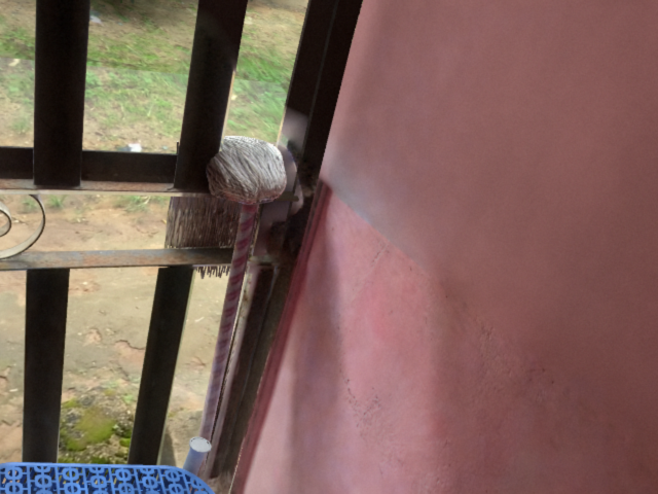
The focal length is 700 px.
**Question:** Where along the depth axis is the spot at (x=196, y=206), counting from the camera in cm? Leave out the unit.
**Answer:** 90

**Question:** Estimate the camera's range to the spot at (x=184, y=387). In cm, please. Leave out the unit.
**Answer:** 250

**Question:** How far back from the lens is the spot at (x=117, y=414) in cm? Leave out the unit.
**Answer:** 230

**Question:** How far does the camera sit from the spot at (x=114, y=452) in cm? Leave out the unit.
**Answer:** 220

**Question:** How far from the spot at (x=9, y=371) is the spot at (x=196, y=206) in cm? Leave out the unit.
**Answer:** 188

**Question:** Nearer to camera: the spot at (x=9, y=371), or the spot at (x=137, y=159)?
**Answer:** spot at (x=137, y=159)

